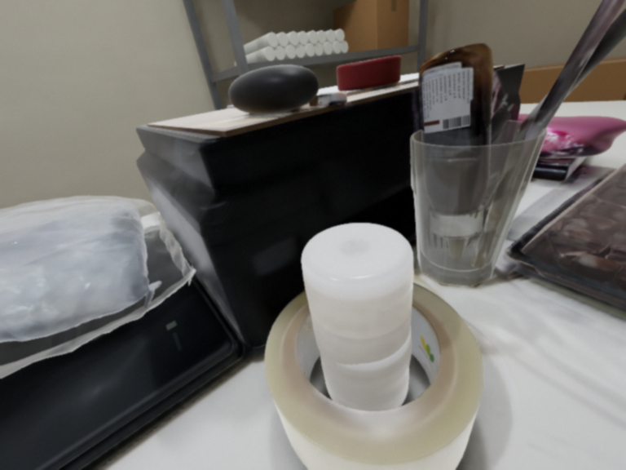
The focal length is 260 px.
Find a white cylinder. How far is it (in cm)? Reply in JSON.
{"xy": [370, 303], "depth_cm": 10.8}
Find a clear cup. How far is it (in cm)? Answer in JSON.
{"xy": [451, 193], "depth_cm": 18.5}
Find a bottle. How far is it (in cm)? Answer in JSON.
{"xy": [454, 110], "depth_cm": 18.3}
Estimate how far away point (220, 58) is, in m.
1.362
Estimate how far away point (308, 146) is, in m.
0.176
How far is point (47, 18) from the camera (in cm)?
98.4
